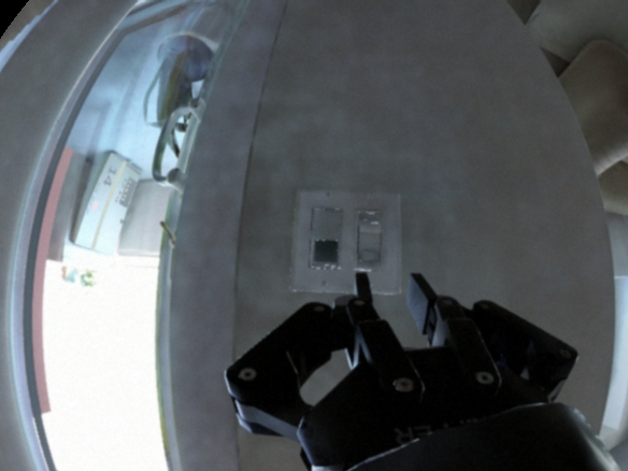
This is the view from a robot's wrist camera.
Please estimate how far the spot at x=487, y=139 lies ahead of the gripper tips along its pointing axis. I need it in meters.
Projected onto the approach axis, the distance from the fingertips to the spot at x=487, y=139 comes to 0.202 meters.
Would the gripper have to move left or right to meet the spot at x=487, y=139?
With the gripper as reference, the spot at x=487, y=139 sits to the right.
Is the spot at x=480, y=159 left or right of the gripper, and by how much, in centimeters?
The left/right gap between the gripper fingers and the spot at x=480, y=159 measures 15.8 centimeters to the right.
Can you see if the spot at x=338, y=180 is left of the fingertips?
Yes.
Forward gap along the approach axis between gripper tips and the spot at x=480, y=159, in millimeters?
Along where the gripper points, the separation between its tips and the spot at x=480, y=159 is 184 millimeters.
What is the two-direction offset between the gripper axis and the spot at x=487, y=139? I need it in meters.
The sideways and vertical offset from the gripper's axis to the spot at x=487, y=139 is 0.180 meters to the right and 0.126 meters up.
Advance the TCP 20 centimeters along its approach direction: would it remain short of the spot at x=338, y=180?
No.
